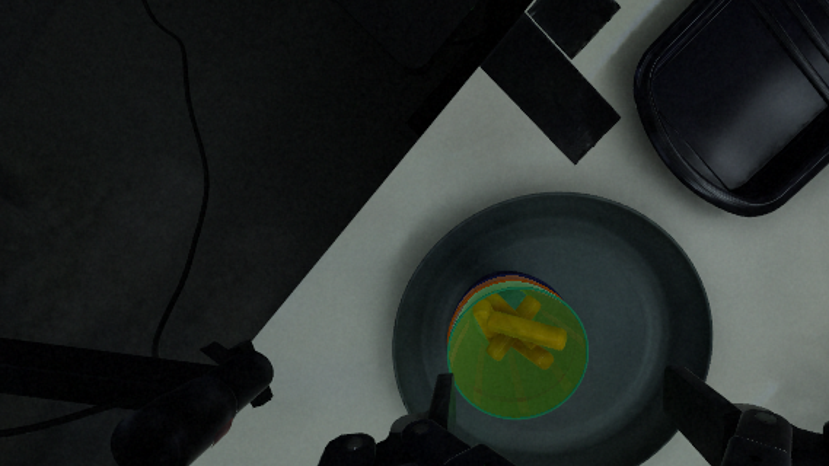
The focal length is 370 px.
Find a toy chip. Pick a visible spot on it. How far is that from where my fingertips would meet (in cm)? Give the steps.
Where the fingertips would meet: pixel (552, 376), depth ≈ 16.8 cm
Toy chip: pixel (493, 322), depth ≈ 23.8 cm
Ahead = object depth − fingertip depth = 23.8 − 16.8 = 7.0 cm
Right of the fingertips ≈ -2.1 cm
Down from the fingertips ≈ -1.5 cm
Straight-line distance = √(ahead² + right² + down²) = √(7.0² + (-2.1)² + (-1.5)²) = 7.5 cm
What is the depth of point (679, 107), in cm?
29.0
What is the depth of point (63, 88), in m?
1.014
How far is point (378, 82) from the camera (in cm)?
101.1
